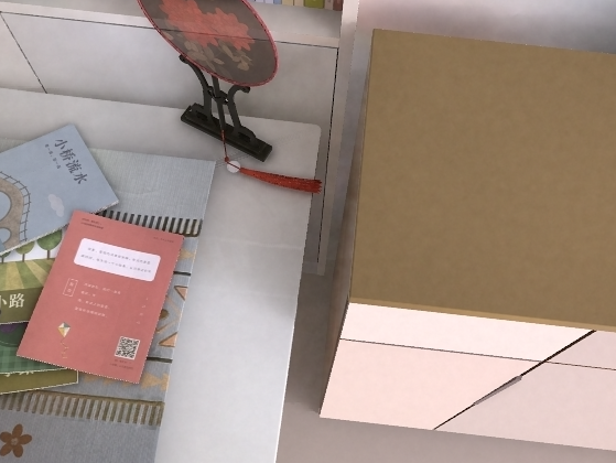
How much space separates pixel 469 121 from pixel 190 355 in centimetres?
49.0

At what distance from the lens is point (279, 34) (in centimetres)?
89.1

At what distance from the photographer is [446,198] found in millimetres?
734

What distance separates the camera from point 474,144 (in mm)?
765

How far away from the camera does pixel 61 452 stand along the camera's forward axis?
2.732ft

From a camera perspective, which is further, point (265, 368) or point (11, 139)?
point (11, 139)

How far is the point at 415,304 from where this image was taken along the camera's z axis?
26.84 inches

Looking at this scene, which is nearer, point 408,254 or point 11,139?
point 408,254

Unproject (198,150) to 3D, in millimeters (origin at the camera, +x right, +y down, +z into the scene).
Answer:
(-176, -130, 1027)

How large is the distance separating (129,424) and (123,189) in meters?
0.358

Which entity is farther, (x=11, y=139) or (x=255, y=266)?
(x=11, y=139)

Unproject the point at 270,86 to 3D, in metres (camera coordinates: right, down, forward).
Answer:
(-0.059, -0.227, 1.000)

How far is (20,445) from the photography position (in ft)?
2.740

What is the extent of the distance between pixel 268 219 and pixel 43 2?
1.440 ft

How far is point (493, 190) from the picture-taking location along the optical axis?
2.429 feet

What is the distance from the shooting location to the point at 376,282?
69.0 cm

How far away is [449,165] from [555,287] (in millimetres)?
184

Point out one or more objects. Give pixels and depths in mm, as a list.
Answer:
- olive green book (18, 383): 862 mm
- pink book (99, 255): 934 mm
- red tassel (282, 179): 997 mm
- red rimmed round fan (219, 38): 802 mm
- black fan stand (247, 146): 1010 mm
